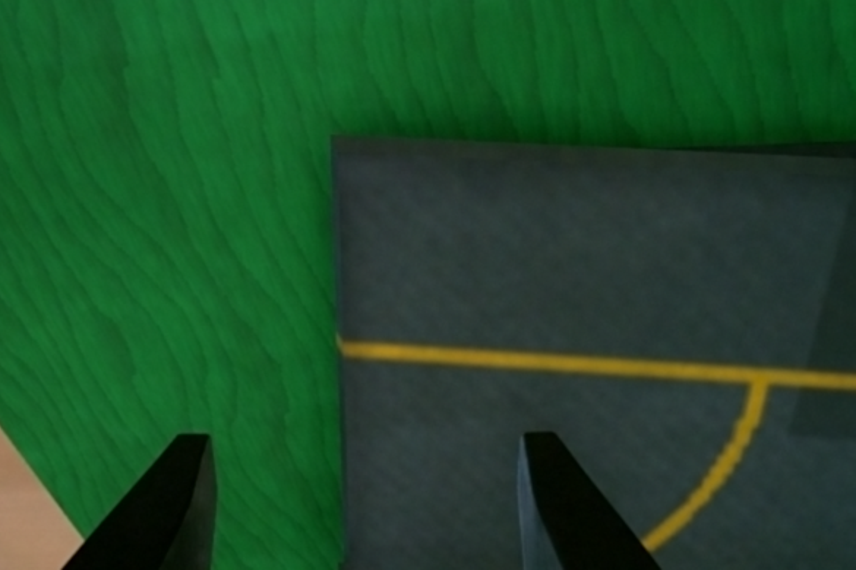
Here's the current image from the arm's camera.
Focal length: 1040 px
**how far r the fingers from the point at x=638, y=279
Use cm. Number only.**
4.0

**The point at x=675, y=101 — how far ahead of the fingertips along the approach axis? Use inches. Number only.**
0.8

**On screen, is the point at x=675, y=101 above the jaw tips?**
yes

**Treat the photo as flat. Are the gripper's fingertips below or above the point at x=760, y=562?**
above

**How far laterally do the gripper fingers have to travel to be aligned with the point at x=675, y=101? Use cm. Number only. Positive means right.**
3.7

